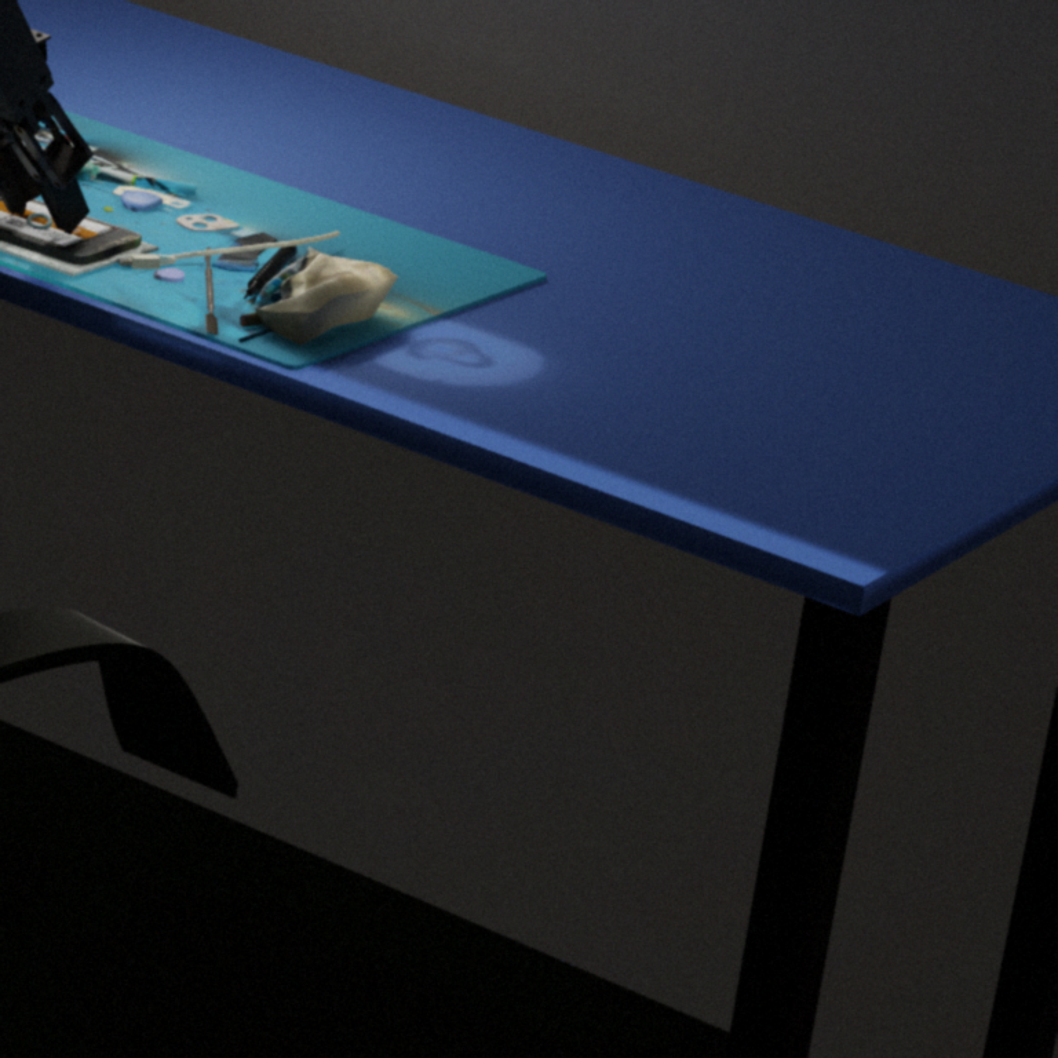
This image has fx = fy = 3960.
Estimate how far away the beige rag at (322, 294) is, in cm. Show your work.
True size ≈ 5.2 cm
Opposite edges: (296, 272), (355, 322)
Apparent size = √((355 - 296)² + (322 - 272)²) = 77 px
Depth = focal length · true size / apparent size = 3960 · 5.2 / 77 = 267.4 cm
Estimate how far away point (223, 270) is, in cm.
269.6
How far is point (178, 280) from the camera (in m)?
2.662
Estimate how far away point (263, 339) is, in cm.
258.2
